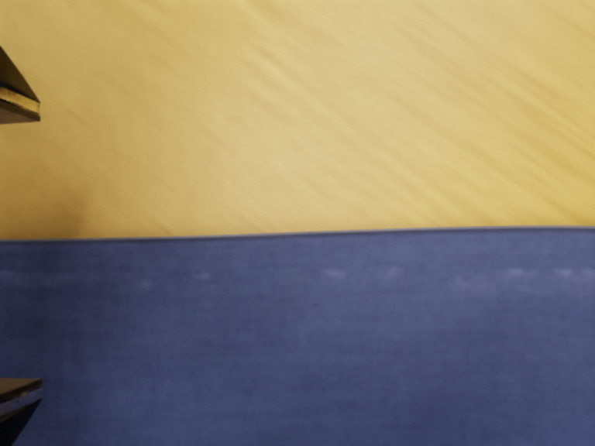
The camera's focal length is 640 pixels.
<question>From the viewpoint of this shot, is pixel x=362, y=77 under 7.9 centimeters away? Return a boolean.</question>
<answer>False</answer>
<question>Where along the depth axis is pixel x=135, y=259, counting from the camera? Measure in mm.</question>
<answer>About 191 millimeters.</answer>
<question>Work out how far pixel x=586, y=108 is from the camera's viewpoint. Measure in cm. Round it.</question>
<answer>About 18 centimeters.</answer>
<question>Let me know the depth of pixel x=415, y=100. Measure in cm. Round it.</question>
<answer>About 19 centimeters.</answer>
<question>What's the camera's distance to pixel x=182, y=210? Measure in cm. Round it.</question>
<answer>About 19 centimeters.</answer>
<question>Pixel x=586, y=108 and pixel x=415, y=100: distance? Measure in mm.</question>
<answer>About 47 millimeters.</answer>
